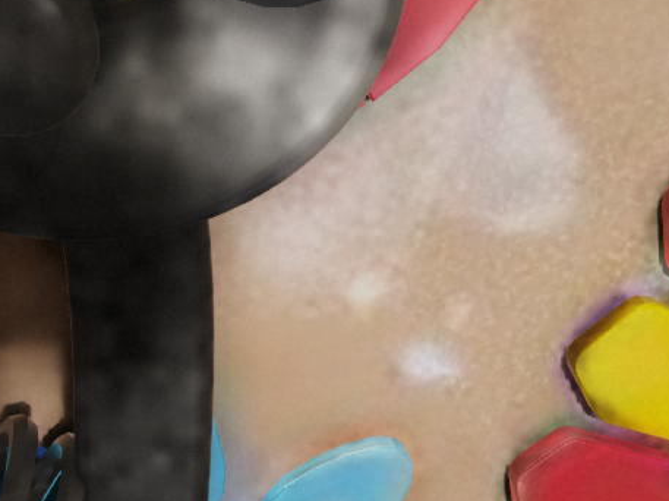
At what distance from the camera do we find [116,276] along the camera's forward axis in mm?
95

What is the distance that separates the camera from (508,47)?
0.356 feet

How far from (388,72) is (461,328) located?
0.089ft

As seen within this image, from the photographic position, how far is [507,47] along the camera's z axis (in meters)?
0.109

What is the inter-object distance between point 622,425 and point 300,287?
35 millimetres

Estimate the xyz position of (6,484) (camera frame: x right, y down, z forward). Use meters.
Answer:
(-0.028, 0.020, 0.098)

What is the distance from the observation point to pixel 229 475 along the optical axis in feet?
0.387

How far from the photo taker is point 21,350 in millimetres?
111

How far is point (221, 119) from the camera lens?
0.295 ft

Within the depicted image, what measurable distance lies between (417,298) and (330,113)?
29mm

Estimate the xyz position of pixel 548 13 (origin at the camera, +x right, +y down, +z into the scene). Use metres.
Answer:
(0.019, -0.021, 0.108)

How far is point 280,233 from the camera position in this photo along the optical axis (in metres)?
0.111

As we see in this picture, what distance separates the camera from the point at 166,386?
9.8cm

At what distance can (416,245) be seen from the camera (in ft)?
0.371

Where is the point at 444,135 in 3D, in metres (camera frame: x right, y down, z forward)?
(0.010, -0.010, 0.110)
